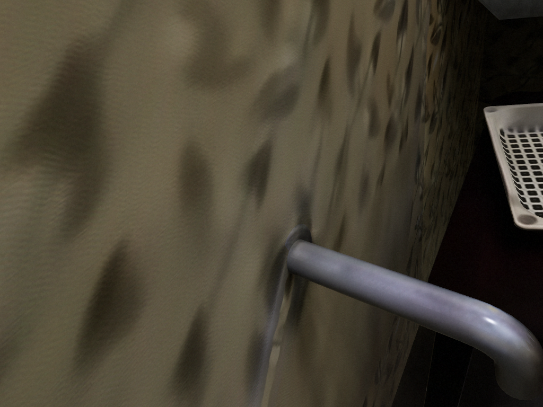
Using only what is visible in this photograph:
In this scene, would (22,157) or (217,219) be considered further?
(217,219)

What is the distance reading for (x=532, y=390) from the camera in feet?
0.836

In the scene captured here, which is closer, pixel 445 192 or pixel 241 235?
pixel 241 235

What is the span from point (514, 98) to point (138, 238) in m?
0.711

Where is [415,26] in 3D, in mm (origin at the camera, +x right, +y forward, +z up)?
(184, 511, 226)

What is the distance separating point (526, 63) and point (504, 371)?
1.088 metres

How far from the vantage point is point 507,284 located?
0.391 metres

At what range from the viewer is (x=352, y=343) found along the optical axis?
0.503m

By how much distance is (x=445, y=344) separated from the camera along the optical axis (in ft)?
1.445

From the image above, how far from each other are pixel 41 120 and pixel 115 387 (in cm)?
12.6

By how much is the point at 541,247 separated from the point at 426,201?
13.72 inches

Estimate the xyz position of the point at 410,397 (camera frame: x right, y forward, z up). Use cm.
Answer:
(28.2, 81.0, -39.3)

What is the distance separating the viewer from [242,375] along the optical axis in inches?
11.25

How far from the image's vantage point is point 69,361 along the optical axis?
6.51 inches

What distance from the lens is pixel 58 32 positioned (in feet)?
0.460

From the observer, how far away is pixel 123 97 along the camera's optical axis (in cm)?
16.6

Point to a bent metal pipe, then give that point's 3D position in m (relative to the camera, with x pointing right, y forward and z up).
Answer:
(332, 267), at (0.045, 0.294, -0.047)

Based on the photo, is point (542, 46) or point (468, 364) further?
point (542, 46)
